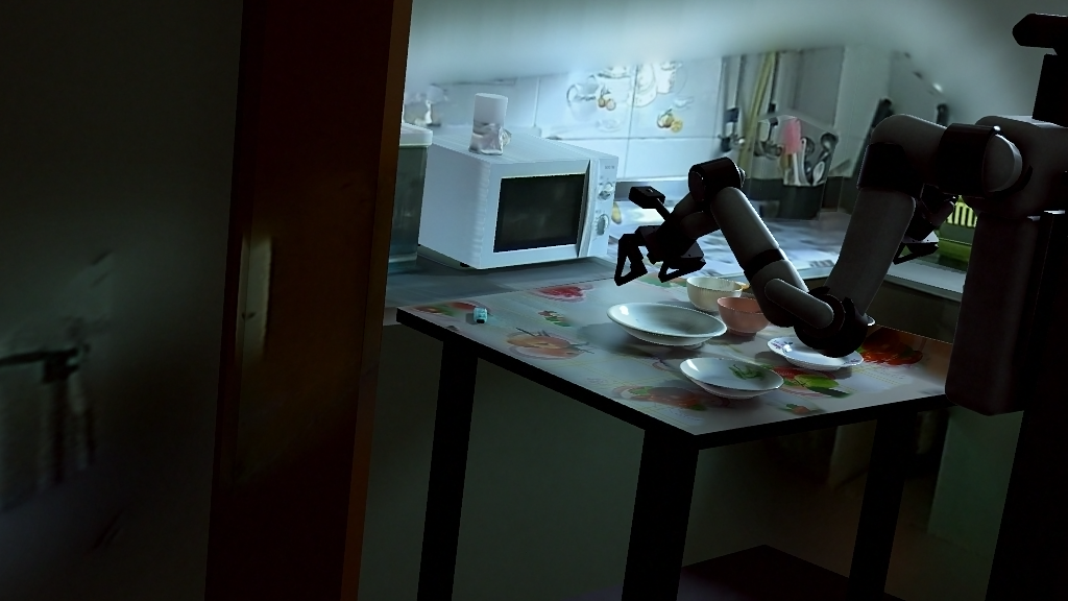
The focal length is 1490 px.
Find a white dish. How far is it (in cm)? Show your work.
Position in the image: (666, 317)
Opposite edges: (608, 316), (723, 332)
Apparent span = √((723 − 608)² + (332 − 316)²) = 116 px
Physical span ≈ 19.9 cm
Distance from the camera = focal length × physical span / apparent span = 1490 × 19.9 / 116 = 255.6 cm
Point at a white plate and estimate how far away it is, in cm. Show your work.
Position in the image: (744, 383)
Opposite edges: (681, 370), (779, 387)
Apparent span = √((779 − 681)² + (387 − 370)²) = 99 px
Physical span ≈ 15.4 cm
Distance from the camera = focal length × physical span / apparent span = 1490 × 15.4 / 99 = 231.8 cm
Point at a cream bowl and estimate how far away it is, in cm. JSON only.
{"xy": [709, 290], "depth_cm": 279.2}
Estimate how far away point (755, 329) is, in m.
2.659
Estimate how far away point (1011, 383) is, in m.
2.077
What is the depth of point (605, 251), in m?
3.224
